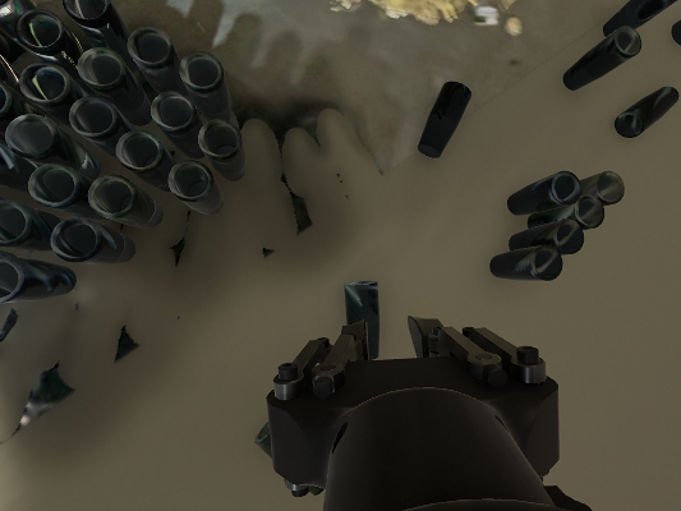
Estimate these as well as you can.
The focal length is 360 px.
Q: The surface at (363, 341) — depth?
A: Approx. 172 millimetres.
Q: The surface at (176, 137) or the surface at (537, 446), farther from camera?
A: The surface at (176, 137).
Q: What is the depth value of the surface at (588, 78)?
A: Approx. 288 millimetres.
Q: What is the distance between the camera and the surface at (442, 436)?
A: Approx. 69 millimetres.
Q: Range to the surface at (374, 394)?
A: Approx. 114 millimetres.
